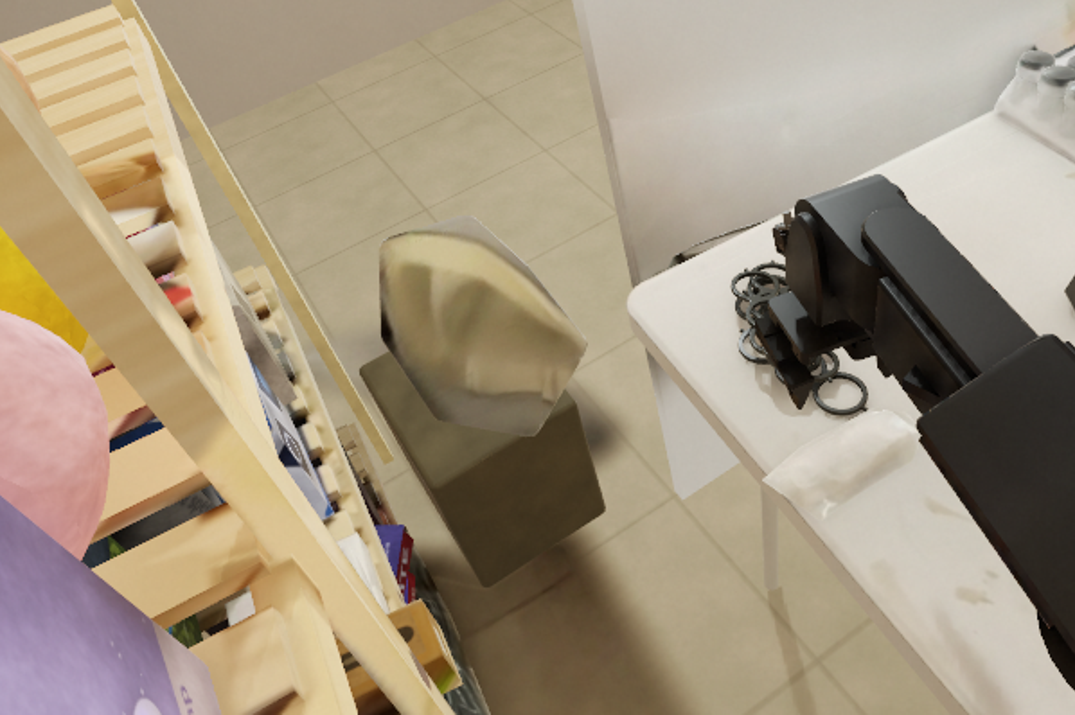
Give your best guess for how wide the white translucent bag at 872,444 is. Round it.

7cm

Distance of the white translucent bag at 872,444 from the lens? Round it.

82cm

